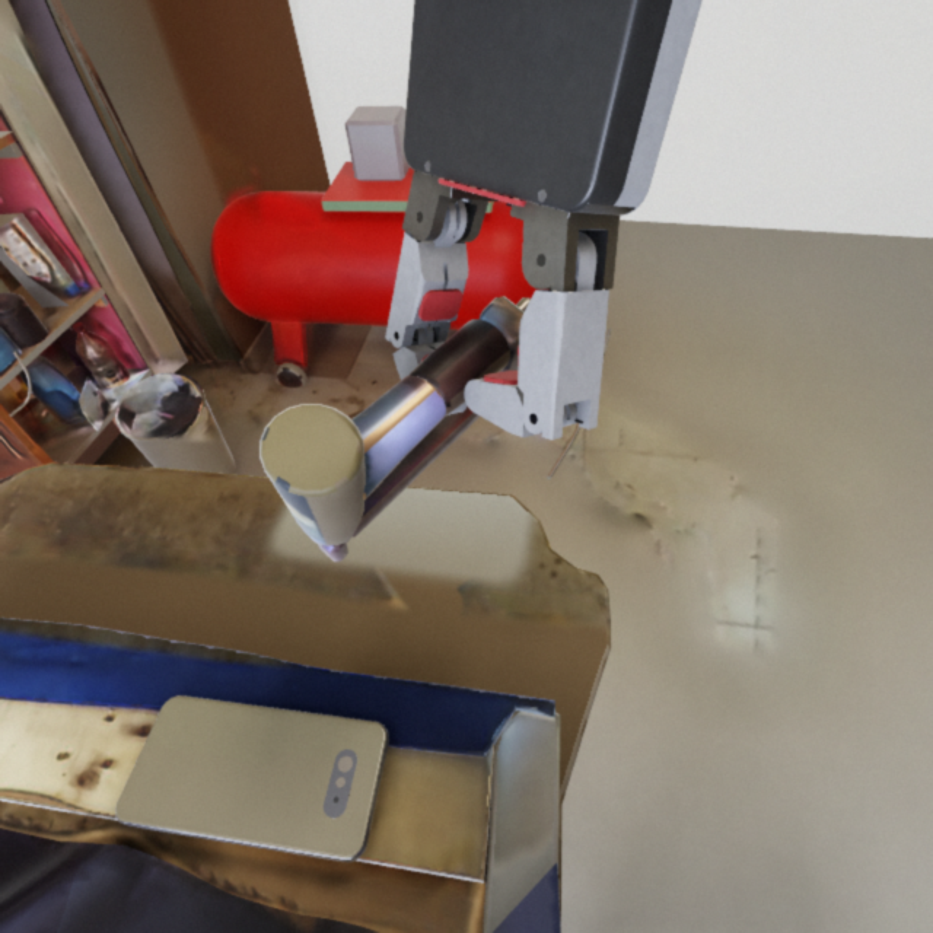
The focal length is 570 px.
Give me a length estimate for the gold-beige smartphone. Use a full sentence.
The span of the gold-beige smartphone along its longest direction is 16.7 cm.
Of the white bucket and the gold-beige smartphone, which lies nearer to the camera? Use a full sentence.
The nearer to the camera, of the white bucket and the gold-beige smartphone, is the gold-beige smartphone.
